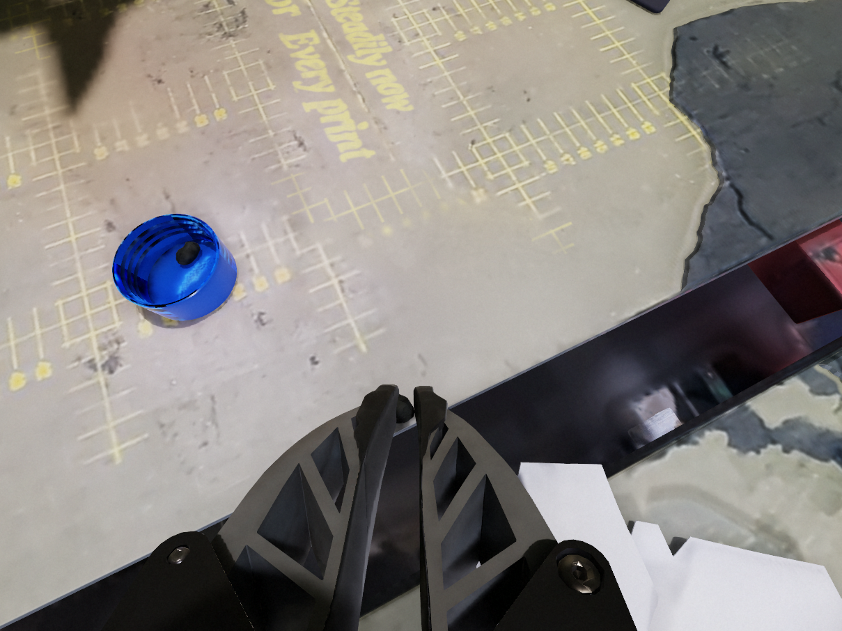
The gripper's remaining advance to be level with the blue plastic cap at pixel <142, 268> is 68mm.
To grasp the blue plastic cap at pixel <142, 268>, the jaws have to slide left.
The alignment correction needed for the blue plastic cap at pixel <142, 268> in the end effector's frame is 113mm to the left and 21mm up.
